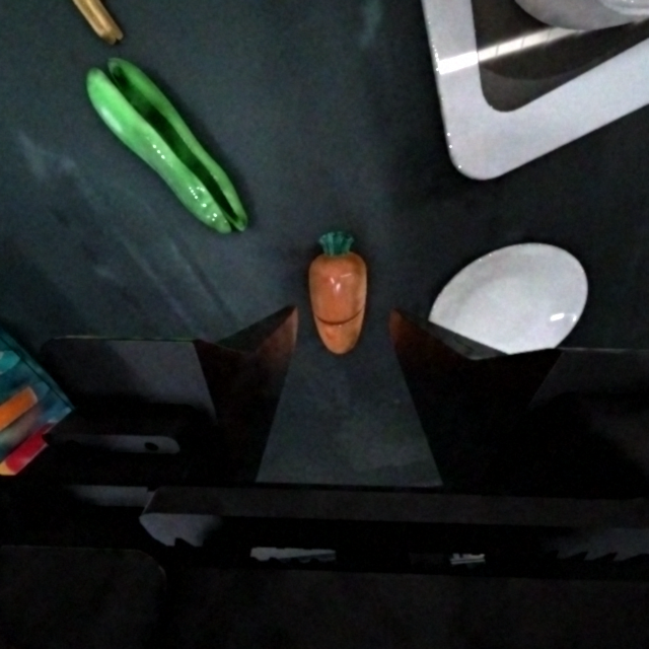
Determine the axial distance between the fingertips and the spot at (123, 116). Give it in mm.
Still 37 millimeters.

Please give the horizontal and the vertical move that line up the jaws with the green toy vegetable @ (130, 129). Give it in mm.
You'd go 102 millimeters left and 80 millimeters up.

How far off is the light brown sticks @ (99, 19) from the fingertips in each gripper direction in mm?
Estimate: 108 millimeters left, 119 millimeters up and 49 millimeters forward.

Tell me how the hand must move, in its own frame, to be at the orange toy vegetable @ (329, 278). Give it in mm.
The orange toy vegetable @ (329, 278) is 7 millimeters left, 14 millimeters up and 19 millimeters forward.

find the forward offset of the spot at (260, 28) from the fingertips along the gripper's axis
Give it in mm.
About 55 millimeters.

Which side would I find the spot at (123, 116) on relative to my fingers, left or right?
Should be left.

lateral delta fingertips to the spot at (183, 111)
Give it in mm.
From here, 84 millimeters left.

Which way to the spot at (260, 28) from the tool tip, left or right?
The answer is left.

